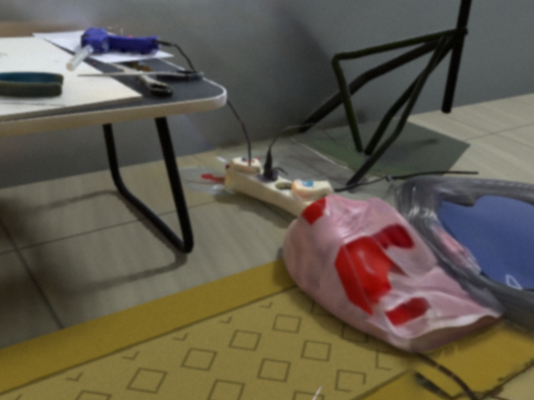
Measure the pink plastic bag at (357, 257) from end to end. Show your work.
Actual size ≈ 26.4 cm
Opposite edges: (303, 209), (454, 341)
Size in pixels = √((454 − 303)² + (341 − 209)²) = 201 px
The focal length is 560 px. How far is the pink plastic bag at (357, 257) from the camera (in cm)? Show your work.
Depth = focal length × actual size / size in pixels = 560 × 26.4 / 201 = 73.6 cm
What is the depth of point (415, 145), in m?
1.39
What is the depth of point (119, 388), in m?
0.58
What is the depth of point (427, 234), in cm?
84.8
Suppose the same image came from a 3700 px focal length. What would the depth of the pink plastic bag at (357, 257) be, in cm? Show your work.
Depth = focal length × actual size / size in pixels = 3700 × 26.4 / 201 = 486.0 cm
